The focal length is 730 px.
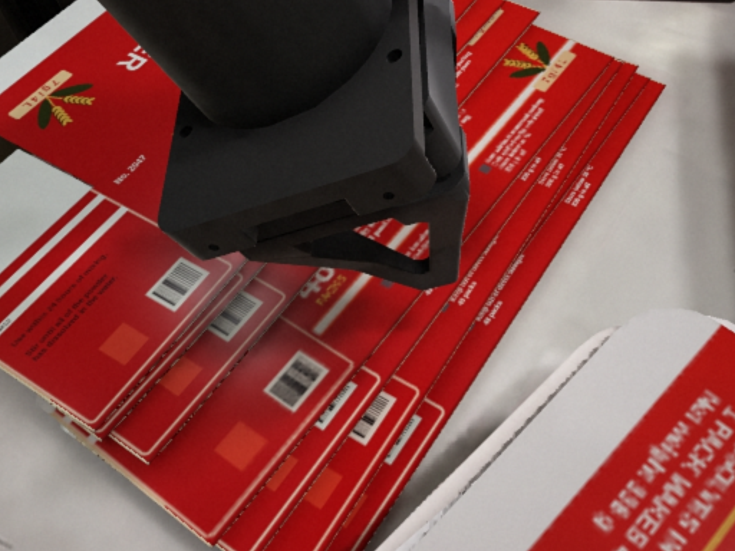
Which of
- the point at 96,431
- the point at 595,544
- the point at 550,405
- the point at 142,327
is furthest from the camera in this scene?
the point at 142,327

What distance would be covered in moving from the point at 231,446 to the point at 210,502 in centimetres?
2.3

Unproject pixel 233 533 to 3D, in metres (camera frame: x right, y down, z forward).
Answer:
(-0.050, 0.097, 0.275)

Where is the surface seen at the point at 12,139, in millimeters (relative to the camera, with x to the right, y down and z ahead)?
(-182, -70, 386)

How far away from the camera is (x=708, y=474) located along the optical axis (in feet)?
0.650

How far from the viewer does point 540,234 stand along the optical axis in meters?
0.350

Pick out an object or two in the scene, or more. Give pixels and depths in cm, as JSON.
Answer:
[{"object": "red carton", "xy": [178, 389], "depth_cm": 30.4}]

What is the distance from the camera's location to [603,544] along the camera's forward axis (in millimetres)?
191

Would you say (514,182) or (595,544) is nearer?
(595,544)

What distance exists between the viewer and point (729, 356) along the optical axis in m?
0.218

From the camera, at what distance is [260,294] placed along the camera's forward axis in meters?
0.327

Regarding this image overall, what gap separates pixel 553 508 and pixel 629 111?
10.38 inches

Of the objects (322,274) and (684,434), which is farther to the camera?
(322,274)

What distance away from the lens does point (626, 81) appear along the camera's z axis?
39.6cm

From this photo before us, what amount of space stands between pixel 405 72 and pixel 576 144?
0.238m

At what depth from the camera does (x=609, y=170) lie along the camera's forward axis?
369mm

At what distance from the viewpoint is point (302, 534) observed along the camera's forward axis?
0.275 m

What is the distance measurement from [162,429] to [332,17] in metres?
0.196
